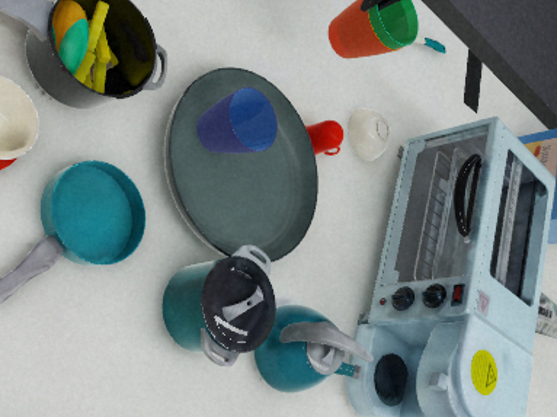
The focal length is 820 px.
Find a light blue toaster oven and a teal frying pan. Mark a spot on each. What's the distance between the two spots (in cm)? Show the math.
Light blue toaster oven: at (428, 379), depth ~ 109.4 cm
Teal frying pan: at (87, 234), depth ~ 90.0 cm
Offset in the image plane ~ 42.8 cm
Depth offset = 109.4 - 90.0 = 19.4 cm
Distance = sqrt(offset in the image plane**2 + depth offset**2) = sqrt(42.8**2 + 19.4**2) = 47.0 cm
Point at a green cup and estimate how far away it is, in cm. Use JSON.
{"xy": [400, 31], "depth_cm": 102.9}
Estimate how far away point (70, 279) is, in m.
0.884
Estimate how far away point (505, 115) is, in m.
1.620
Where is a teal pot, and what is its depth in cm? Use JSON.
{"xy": [183, 310], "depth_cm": 93.5}
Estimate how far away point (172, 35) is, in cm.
101.1
